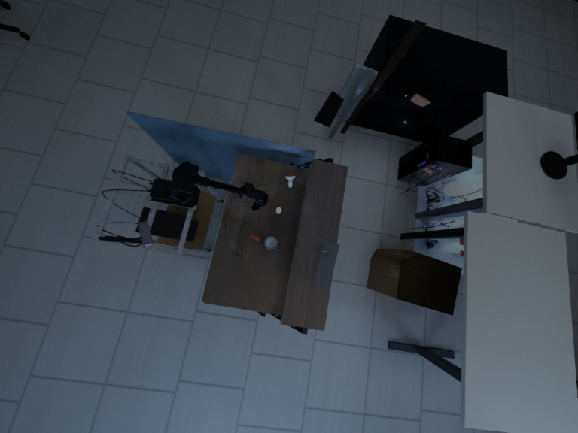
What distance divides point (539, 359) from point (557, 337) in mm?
184

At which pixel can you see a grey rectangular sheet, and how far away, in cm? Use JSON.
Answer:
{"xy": [327, 271], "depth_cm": 94.1}

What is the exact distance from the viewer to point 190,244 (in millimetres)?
1526

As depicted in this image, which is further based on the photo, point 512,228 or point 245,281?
point 512,228

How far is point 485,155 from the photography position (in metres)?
1.32

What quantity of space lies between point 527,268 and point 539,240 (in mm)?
212

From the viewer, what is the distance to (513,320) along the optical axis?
1.15 m

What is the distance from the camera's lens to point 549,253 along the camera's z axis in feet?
4.11

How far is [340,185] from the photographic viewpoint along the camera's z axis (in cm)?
102.3

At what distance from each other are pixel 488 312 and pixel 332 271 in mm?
994

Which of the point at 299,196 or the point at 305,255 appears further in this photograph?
the point at 299,196

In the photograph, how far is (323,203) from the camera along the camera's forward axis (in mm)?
996

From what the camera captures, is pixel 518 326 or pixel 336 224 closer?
pixel 336 224

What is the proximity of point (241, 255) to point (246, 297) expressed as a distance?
209 millimetres

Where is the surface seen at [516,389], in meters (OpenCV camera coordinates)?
(1.232, 0.939, 1.087)

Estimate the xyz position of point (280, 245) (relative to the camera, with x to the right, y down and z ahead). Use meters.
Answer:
(-0.046, 0.153, 1.063)

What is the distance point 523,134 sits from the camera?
1.38 meters

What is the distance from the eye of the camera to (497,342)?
1117 mm
